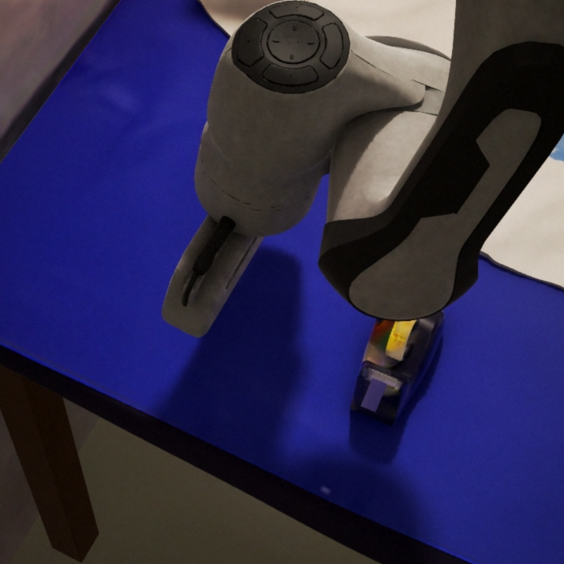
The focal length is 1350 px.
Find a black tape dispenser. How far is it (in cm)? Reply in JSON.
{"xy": [386, 380], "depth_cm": 102.2}
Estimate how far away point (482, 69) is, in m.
0.70
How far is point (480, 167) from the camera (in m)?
0.74
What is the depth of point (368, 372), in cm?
102.4
